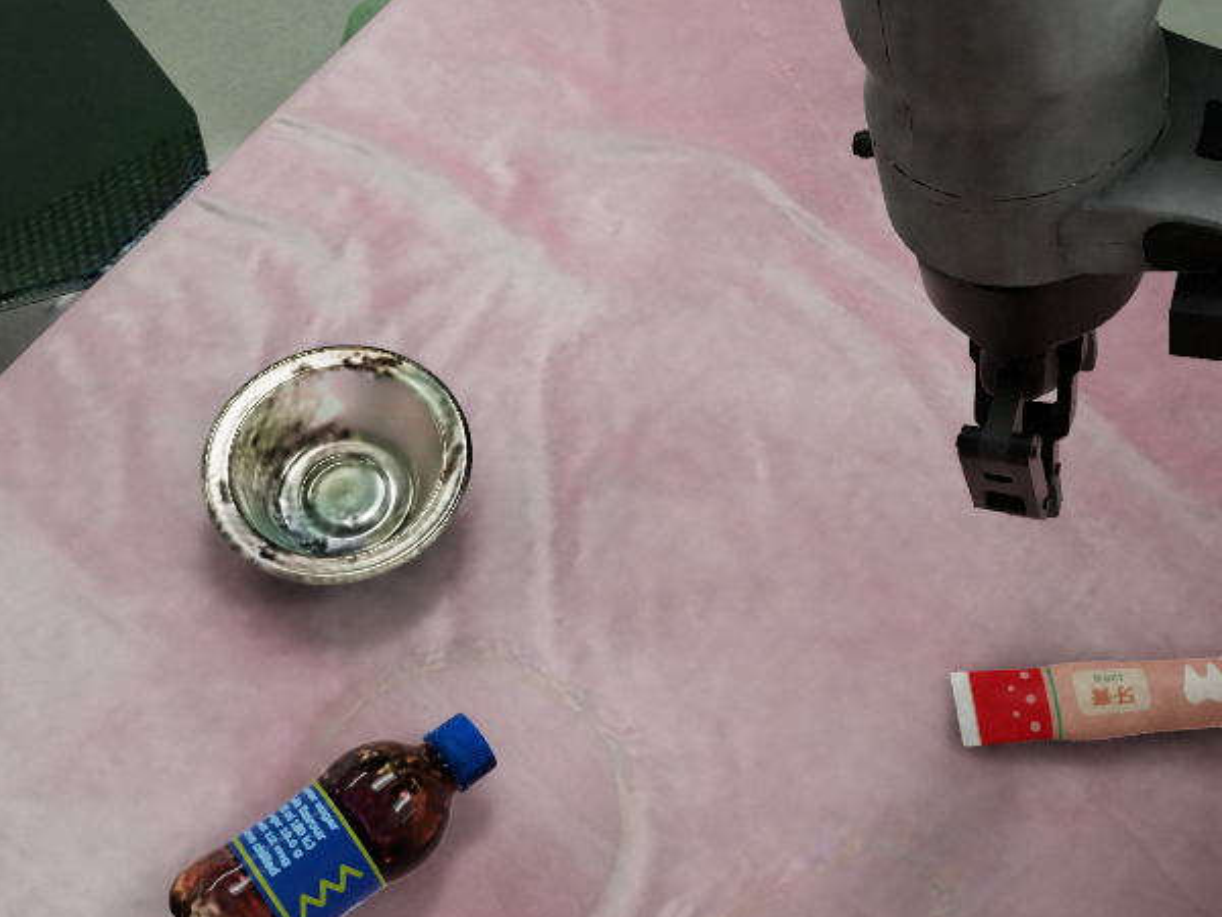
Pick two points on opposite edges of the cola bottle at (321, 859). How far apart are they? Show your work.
Actual size ~ 5.3 cm
Opposite edges: (281, 804), (356, 908)
Size in the image = sqrt((356 - 281)**2 + (908 - 804)**2) = 128 px
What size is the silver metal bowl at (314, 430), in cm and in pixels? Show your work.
Actual size ~ 13.1 cm
Opposite edges: (243, 558), (430, 371)
Size in the image = sqrt((430 - 243)**2 + (558 - 371)**2) = 264 px
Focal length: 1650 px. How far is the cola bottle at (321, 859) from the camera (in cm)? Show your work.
Distance = focal length * actual size / size in the image = 1650 * 5.3 / 128 = 68.3 cm
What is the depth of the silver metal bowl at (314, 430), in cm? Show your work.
Distance = focal length * actual size / size in the image = 1650 * 13.1 / 264 = 81.9 cm
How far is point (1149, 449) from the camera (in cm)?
80.0
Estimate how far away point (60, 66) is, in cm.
141.7
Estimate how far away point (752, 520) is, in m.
0.80
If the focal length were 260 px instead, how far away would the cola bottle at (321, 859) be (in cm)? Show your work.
Distance = focal length * actual size / size in the image = 260 * 5.3 / 128 = 10.8 cm
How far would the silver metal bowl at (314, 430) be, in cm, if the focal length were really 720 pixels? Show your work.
Distance = focal length * actual size / size in the image = 720 * 13.1 / 264 = 35.7 cm
